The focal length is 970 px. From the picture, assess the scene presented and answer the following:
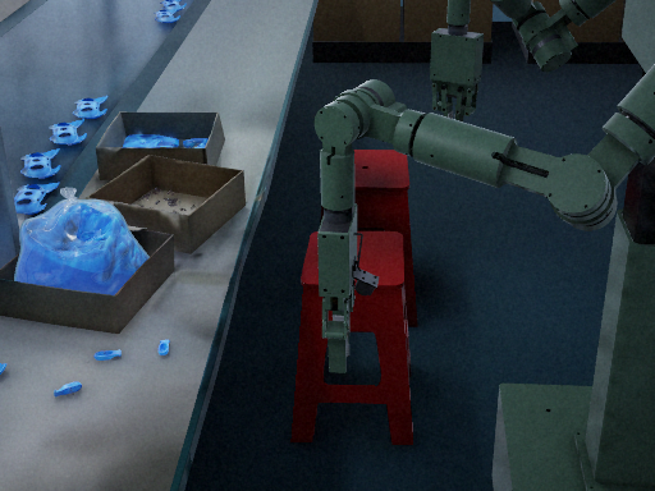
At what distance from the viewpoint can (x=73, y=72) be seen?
2.97 metres

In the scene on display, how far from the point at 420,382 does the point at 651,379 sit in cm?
105.9

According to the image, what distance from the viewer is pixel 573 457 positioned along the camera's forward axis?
1.99m

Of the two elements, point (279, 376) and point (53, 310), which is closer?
point (53, 310)

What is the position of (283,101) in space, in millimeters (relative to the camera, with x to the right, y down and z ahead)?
(-123, -401, 2697)

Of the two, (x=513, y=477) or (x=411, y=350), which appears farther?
(x=411, y=350)

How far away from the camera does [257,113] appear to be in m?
2.62

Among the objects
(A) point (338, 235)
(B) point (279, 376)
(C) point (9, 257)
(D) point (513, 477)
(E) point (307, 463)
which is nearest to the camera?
(A) point (338, 235)

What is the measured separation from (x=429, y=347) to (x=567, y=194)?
73.30 inches

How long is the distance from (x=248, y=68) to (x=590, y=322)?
1.33m

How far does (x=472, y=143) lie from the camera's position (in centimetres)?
113.0

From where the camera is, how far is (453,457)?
2.48 meters

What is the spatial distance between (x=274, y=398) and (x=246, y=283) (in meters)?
0.66

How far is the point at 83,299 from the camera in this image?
5.381 feet

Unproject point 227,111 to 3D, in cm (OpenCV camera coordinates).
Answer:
(-27.3, -36.4, 263.1)

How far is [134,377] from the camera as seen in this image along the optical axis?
60.88 inches

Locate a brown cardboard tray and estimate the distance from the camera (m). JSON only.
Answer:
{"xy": [157, 265], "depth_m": 1.773}

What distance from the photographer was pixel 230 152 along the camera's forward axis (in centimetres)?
237.3

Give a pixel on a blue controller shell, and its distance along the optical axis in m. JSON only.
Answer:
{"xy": [60, 125], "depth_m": 2.527}
